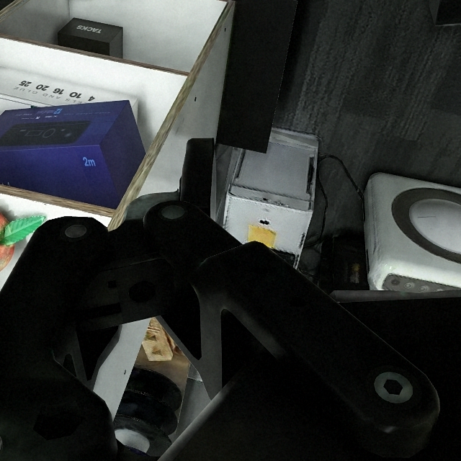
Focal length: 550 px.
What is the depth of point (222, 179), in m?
1.787
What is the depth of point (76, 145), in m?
0.616
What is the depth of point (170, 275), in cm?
11.0
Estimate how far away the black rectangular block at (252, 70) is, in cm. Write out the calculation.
Real size: about 10.8 cm
Opposite edges: (226, 65), (282, 77)
Size in pixels = sqrt((282 - 226)^2 + (77 - 65)^2) = 57 px
Depth = focal length * real size / size in pixels = 550 * 10.8 / 57 = 104.2 cm
